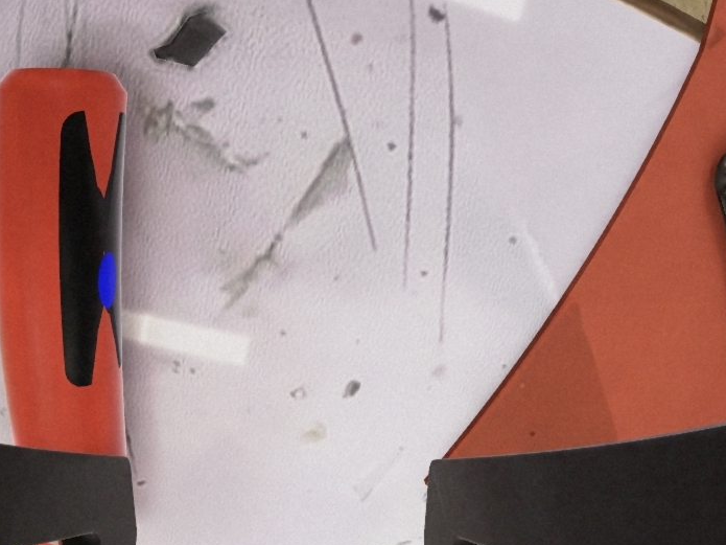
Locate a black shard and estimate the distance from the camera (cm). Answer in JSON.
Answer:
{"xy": [200, 38], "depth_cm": 10.3}

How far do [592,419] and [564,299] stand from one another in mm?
40

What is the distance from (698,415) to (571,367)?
6.0 centimetres

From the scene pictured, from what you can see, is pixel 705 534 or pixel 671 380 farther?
pixel 671 380

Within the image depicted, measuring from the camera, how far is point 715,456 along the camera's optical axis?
2.2cm

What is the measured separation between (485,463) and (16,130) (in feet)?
0.303

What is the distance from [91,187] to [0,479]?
0.067m

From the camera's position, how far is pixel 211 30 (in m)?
0.103

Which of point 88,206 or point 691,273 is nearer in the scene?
point 88,206

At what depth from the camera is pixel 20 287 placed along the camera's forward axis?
87mm

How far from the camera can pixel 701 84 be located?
11.9cm

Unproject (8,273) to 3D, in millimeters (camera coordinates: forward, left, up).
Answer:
(87, 68, -1)

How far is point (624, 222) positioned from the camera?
0.413 ft

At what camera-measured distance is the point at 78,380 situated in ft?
0.318

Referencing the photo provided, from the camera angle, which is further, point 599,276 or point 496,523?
point 599,276

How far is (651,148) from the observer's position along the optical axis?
0.124m

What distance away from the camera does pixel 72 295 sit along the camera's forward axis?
3.62 inches

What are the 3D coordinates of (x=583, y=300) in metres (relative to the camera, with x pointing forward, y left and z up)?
(0.130, -0.057, -0.008)
